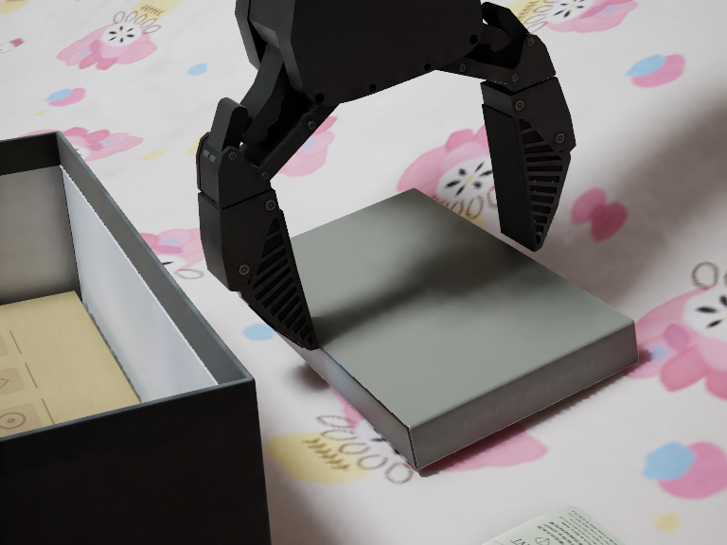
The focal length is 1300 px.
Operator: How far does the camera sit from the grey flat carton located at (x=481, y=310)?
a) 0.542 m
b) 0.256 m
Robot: a)
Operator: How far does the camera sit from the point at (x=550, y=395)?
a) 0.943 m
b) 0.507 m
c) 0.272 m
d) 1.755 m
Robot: b)
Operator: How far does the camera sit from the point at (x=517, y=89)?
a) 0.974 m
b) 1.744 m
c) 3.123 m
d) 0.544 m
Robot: d)
